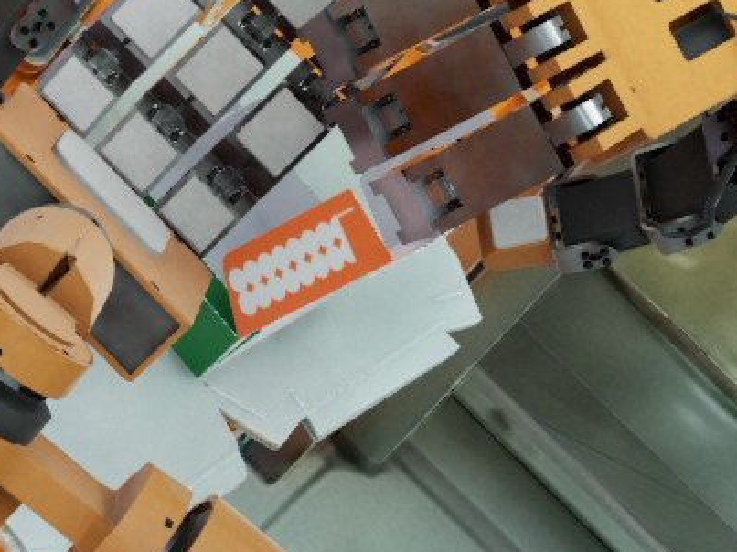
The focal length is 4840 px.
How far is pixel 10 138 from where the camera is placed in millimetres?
1958

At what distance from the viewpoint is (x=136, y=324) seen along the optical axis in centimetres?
196.6

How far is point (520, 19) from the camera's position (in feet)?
6.472

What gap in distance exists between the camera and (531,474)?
3346mm

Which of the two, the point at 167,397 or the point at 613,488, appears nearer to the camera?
the point at 167,397

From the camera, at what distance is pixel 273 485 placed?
10.978ft

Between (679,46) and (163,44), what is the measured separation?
0.248 meters

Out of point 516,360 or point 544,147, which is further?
point 516,360

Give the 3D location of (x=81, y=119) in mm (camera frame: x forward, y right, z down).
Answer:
(2111, -125, -68)

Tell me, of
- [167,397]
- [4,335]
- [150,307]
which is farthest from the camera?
[167,397]

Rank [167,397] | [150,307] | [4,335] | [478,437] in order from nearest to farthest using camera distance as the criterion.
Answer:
[4,335] → [150,307] → [167,397] → [478,437]

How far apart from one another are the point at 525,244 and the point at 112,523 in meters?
0.358

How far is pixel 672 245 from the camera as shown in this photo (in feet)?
6.878

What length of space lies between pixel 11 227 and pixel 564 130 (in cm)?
23.9

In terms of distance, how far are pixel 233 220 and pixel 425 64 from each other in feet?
0.573

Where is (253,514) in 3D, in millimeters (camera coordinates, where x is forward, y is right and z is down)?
(3327, -79, 164)

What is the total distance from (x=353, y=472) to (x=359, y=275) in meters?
1.333

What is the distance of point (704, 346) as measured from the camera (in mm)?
3391

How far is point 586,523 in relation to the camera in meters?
3.329

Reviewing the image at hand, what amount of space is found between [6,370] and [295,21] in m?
0.420

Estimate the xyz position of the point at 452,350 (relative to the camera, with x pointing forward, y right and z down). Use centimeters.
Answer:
(225.9, 3.9, 3.5)

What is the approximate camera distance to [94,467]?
2108mm

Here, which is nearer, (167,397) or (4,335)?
(4,335)
